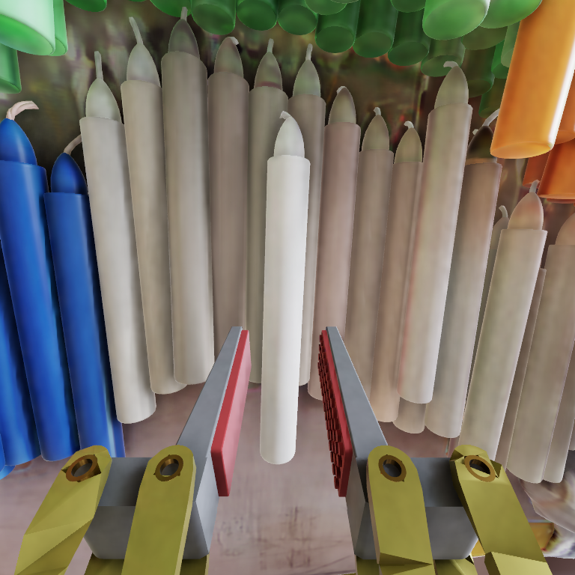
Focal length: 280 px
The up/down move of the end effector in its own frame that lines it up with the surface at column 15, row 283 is 1.7 cm up.
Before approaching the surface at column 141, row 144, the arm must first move 7.7 cm left and 8.5 cm up.
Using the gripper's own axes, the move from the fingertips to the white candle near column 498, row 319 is 13.7 cm right, 1.5 cm down and 5.2 cm forward.
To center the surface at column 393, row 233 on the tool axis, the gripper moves 7.0 cm right and 3.4 cm up.
